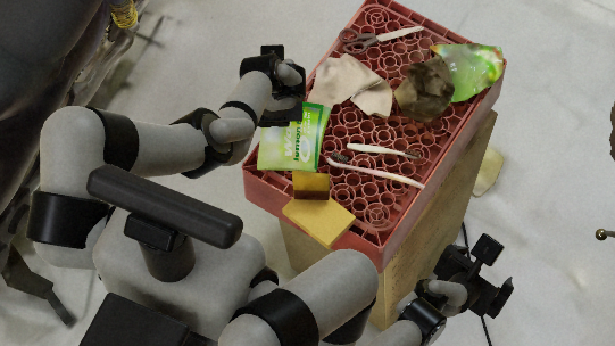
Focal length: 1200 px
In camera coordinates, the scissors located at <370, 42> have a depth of 2.29 m.
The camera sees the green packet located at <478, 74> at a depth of 2.22 m.
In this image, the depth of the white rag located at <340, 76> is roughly 2.24 m.
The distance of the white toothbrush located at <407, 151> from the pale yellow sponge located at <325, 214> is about 0.20 m.
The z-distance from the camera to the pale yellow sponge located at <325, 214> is 2.12 m.
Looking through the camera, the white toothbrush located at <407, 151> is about 2.18 m away.
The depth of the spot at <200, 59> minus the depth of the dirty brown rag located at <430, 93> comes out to 0.84 m.
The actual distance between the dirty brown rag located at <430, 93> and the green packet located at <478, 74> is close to 0.11 m.
